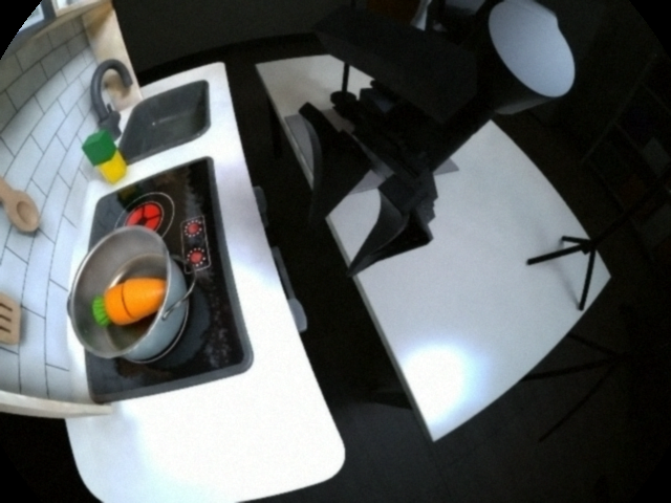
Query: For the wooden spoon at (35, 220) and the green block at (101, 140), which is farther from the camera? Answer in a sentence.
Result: Checking the wooden spoon at (35, 220) against the green block at (101, 140), the farther from the camera turns out to be the green block.
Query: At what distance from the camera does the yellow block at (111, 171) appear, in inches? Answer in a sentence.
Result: The estimated depth of the yellow block at (111, 171) from the camera is 11 inches.
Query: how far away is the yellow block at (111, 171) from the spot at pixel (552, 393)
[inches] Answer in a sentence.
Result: The Euclidean distance from the spot at pixel (552, 393) to the yellow block at (111, 171) measures 54 inches.
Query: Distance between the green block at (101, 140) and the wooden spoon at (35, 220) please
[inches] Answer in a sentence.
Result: The Euclidean distance from the green block at (101, 140) to the wooden spoon at (35, 220) measures 6 inches.
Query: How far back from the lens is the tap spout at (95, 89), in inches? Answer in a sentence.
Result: In this image, the depth of the tap spout at (95, 89) is roughly 10 inches.
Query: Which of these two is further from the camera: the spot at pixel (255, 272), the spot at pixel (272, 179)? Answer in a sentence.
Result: Between the spot at pixel (255, 272) and the spot at pixel (272, 179), the one lying at greater depth is the spot at pixel (272, 179).
